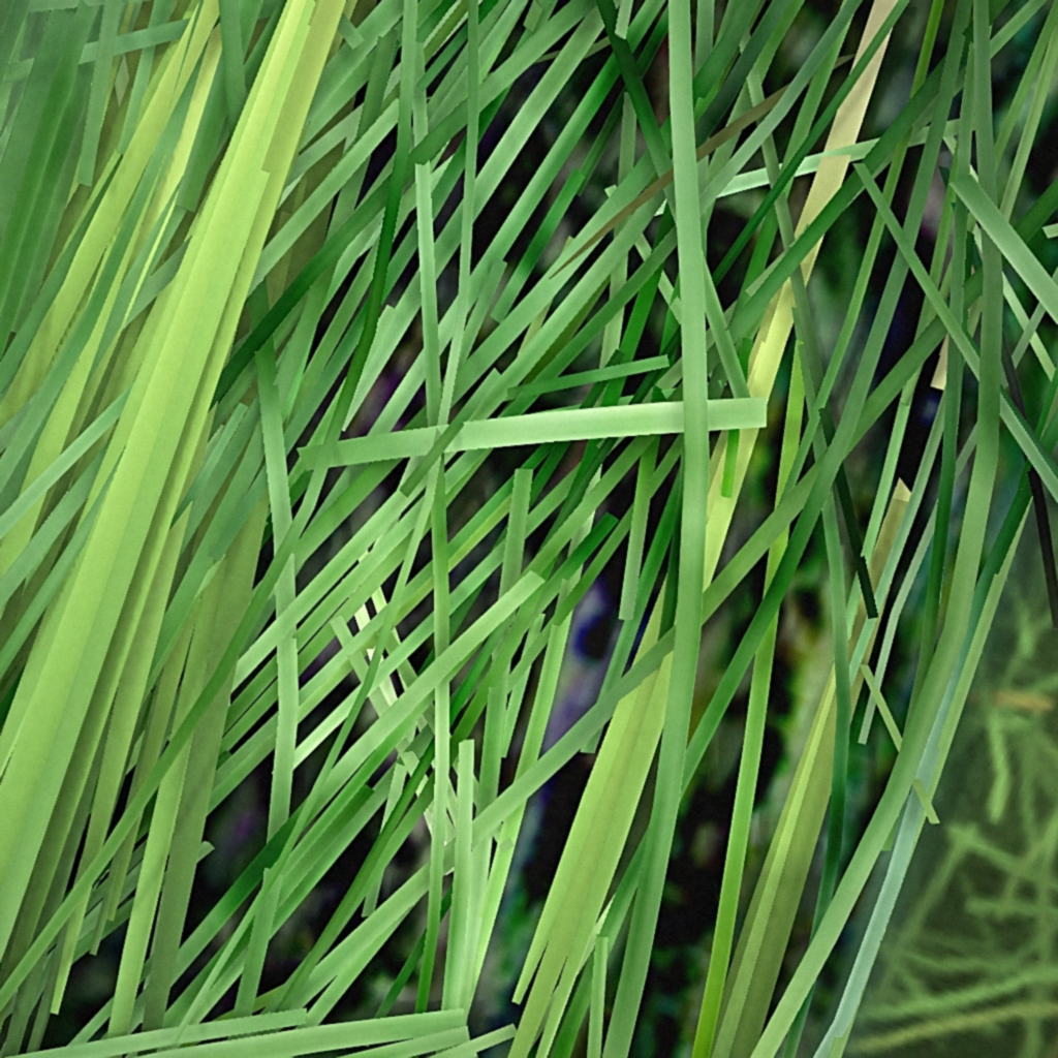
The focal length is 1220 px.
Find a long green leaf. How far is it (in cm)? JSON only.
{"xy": [585, 873], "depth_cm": 23.9}
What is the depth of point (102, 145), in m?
0.224
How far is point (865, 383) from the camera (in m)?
0.221
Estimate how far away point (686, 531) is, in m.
0.219
